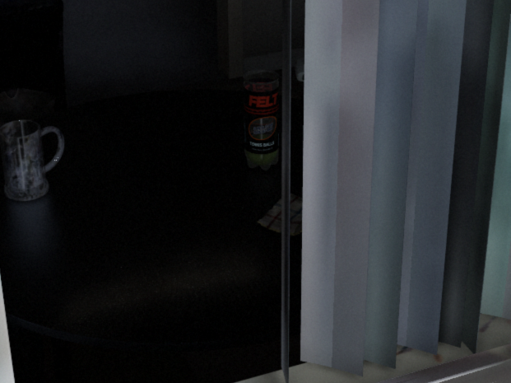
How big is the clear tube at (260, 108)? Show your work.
True size ≈ 21.4 cm
Opposite edges: (260, 69), (260, 168)
Size in the image = 168 - 69 = 99 px
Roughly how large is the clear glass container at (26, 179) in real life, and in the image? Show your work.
True size ≈ 16.7 cm
Opposite edges: (31, 120), (31, 199)
Size in the image = 199 - 120 = 79 px
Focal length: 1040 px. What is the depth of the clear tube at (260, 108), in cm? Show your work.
Distance from the camera = focal length · true size / size in the image = 1040 · 21.4 / 99 = 224.8 cm
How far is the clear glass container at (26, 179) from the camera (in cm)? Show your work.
Distance from the camera = focal length · true size / size in the image = 1040 · 16.7 / 79 = 219.8 cm
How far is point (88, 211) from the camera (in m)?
2.129
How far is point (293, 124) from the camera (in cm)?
246.7
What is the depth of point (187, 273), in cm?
191.2
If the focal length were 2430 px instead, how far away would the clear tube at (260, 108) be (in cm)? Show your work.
Distance from the camera = focal length · true size / size in the image = 2430 · 21.4 / 99 = 525.3 cm
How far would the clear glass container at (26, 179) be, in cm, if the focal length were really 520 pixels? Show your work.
Distance from the camera = focal length · true size / size in the image = 520 · 16.7 / 79 = 109.9 cm
